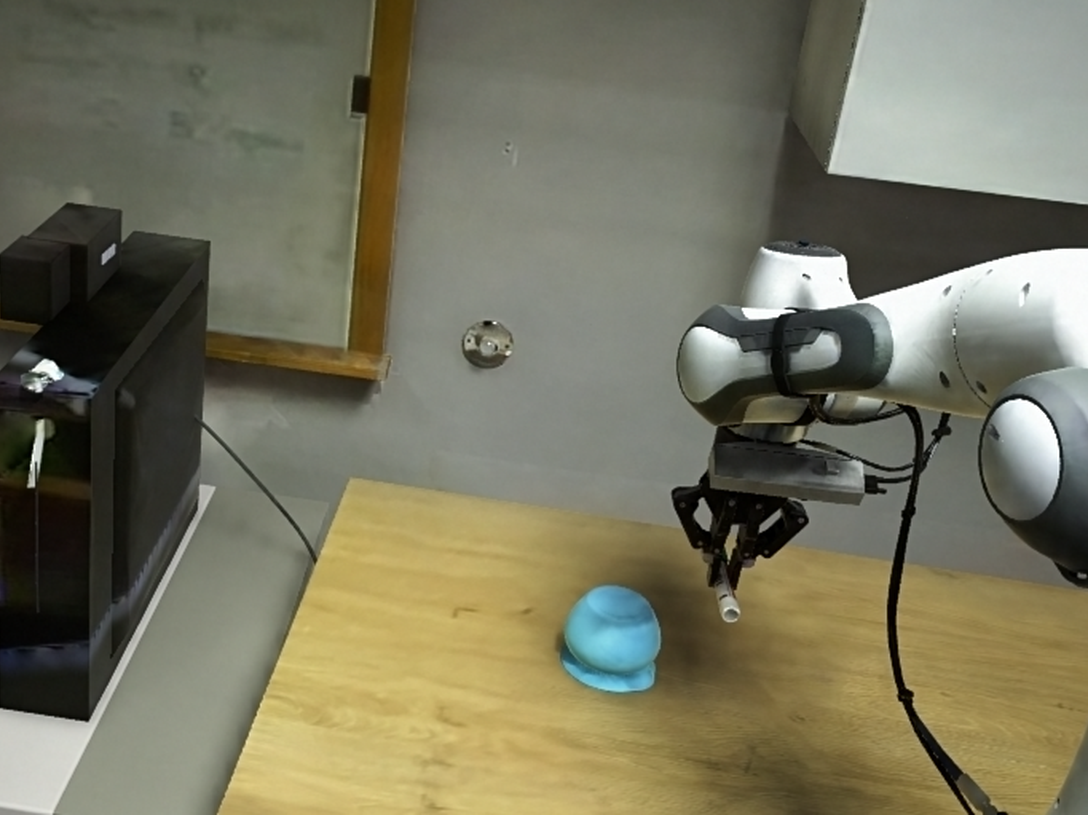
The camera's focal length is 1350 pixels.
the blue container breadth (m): 0.10
